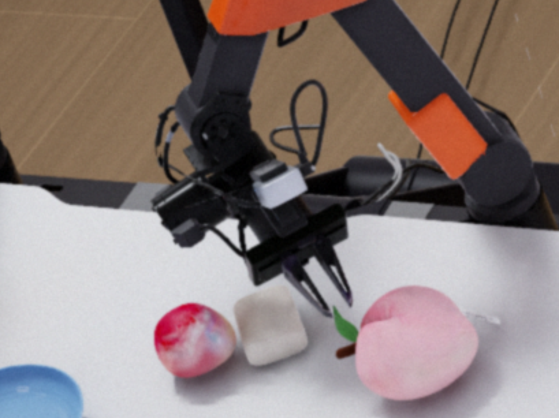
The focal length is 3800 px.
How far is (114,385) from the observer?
377.8 centimetres

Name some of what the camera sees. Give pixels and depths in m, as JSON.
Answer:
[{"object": "white block", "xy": [267, 321], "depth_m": 3.733}, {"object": "pink plush peach", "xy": [428, 346], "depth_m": 3.567}]

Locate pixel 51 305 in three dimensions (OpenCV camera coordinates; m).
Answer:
(-0.235, 0.099, 3.919)

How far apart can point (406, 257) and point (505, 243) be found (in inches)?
4.04

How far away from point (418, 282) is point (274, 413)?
8.36 inches

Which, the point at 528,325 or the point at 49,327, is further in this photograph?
the point at 49,327

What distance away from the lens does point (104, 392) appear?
3774 mm

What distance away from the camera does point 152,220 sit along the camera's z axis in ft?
13.072

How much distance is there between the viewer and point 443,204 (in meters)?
4.238

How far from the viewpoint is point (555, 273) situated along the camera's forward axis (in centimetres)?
370.5

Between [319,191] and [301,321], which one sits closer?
[301,321]

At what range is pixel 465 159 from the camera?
3763 mm

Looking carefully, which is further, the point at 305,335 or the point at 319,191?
the point at 319,191

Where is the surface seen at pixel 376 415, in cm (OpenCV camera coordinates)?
(9.2, 19.7, 361.5)

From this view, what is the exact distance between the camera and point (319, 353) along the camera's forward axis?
3719 millimetres

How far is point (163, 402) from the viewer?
3733 mm

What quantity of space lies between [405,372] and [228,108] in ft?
1.017

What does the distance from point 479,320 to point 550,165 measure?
96.8 cm
